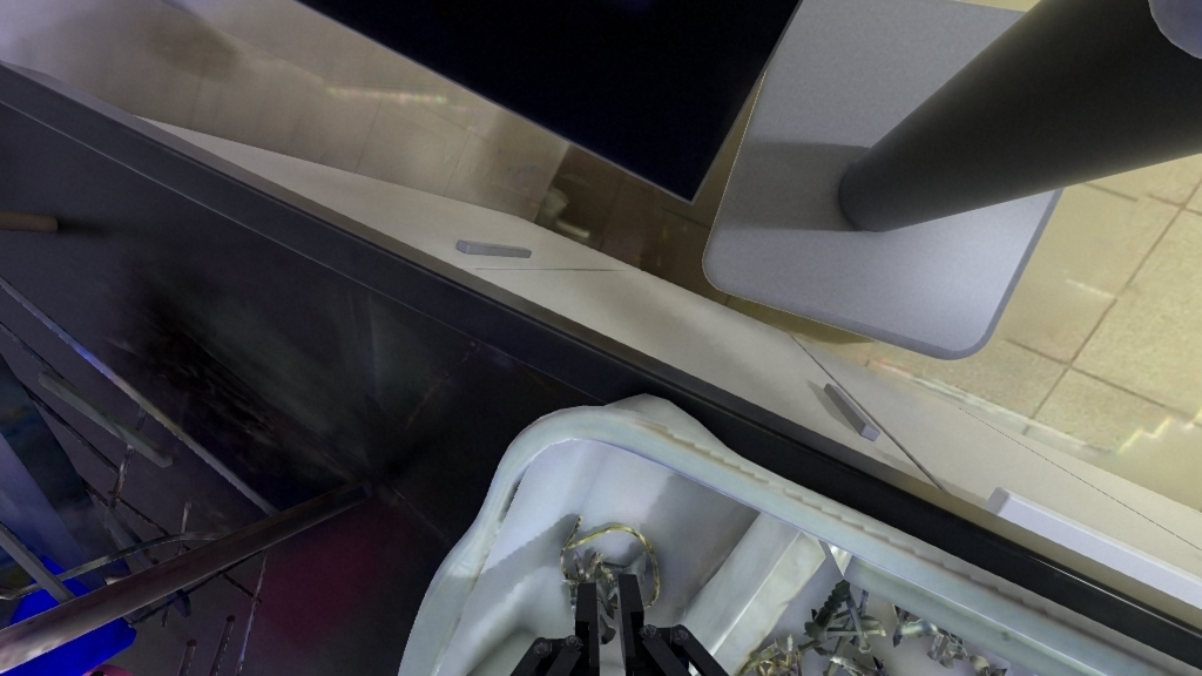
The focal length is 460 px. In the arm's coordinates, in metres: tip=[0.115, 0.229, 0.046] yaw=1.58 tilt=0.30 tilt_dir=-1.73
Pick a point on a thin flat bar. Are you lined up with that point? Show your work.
Thin flat bar: at (100, 417)
Where the gripper would land: (629, 530)
Error right in the image ≈ -0.278 m
Error up in the image ≈ 0.054 m
Image right, in the arm's axes = (cos(yaw), sin(yaw)) = (cos(1.58), sin(1.58)) = (-0.009, 1.000)
Image up, in the arm's axes = (-sin(yaw), cos(yaw)) = (-1.000, -0.009)
Move = error right × image right + error up × image up = -0.278 × (-0.009, 1.000) + 0.054 × (-1.000, -0.009) = (-0.051, -0.278) m
Target = tip + move = (0.115, 0.229) + (-0.051, -0.278) = (0.064, -0.049) m
Distance to move = √((-0.051)² + (-0.278)²) = 0.283 m
Lined up (within 0.02 m)? 0.283 ≥ 0.02, so no
